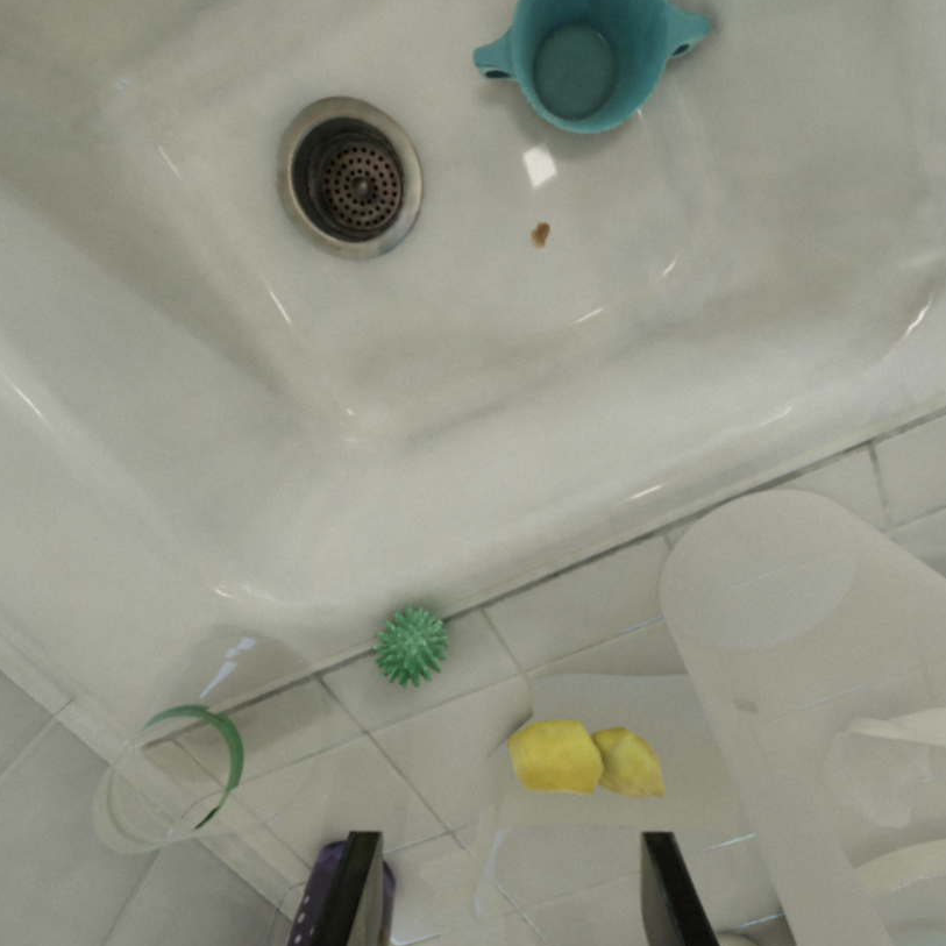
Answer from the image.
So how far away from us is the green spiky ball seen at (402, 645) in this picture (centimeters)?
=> 25.9 cm
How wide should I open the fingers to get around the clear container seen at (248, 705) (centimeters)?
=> 8.6 cm
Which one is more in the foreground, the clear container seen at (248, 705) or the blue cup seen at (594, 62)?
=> the clear container
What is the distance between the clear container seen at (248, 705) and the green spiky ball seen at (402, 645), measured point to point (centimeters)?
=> 12.3 cm
